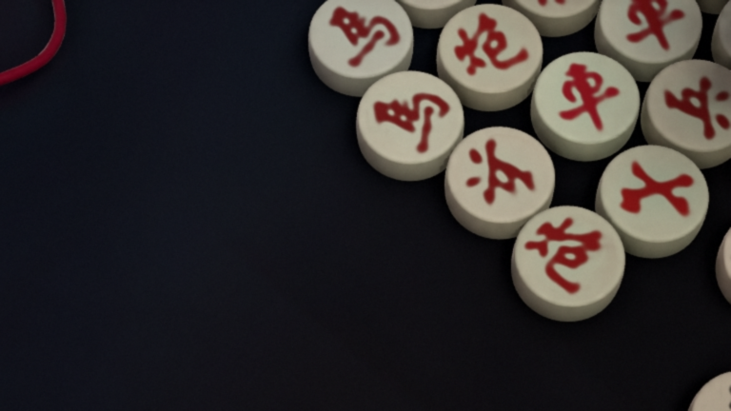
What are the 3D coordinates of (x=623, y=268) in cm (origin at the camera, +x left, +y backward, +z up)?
(-6.1, -39.6, -1.5)

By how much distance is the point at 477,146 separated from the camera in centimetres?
41.0

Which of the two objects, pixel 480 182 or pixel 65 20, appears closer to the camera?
pixel 480 182

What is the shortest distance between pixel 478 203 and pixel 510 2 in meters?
0.060

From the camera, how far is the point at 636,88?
41.7cm

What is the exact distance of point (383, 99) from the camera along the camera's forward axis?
41.6 cm

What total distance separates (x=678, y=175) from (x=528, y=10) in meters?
0.058

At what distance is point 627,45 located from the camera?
0.423 meters

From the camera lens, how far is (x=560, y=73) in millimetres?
419

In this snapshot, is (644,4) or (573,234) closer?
(573,234)

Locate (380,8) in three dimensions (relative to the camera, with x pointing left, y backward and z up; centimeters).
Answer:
(-0.4, -42.8, 5.0)

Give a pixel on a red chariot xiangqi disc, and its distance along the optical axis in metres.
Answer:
[590,123], 0.413 metres

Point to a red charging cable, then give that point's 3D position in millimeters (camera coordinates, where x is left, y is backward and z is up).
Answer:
(48,51), at (80, -423, 39)

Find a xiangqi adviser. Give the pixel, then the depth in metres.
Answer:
(647, 200), 0.404 metres

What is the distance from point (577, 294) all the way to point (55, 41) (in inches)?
5.74

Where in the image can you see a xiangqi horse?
[400,134]

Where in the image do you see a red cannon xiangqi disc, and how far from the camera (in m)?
(510, 50), 0.422 m

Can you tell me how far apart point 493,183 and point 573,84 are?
0.034 metres

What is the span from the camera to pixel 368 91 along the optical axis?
41.7cm

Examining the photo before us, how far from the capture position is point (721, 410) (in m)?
0.380

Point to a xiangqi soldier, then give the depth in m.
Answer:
(488, 163), 0.408 m

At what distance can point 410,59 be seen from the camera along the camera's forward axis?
0.428m
